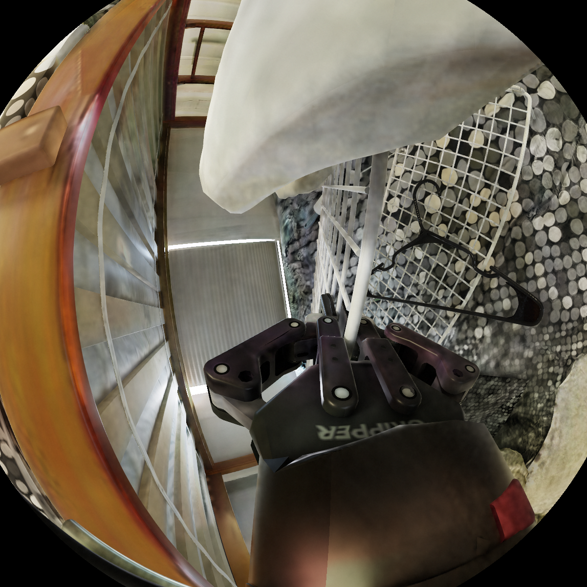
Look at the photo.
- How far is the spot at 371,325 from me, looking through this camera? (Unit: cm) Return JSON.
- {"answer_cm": 12.2}
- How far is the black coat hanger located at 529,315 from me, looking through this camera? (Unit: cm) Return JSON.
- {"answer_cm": 20.1}
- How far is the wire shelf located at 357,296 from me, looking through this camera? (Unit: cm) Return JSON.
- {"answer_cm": 10.2}
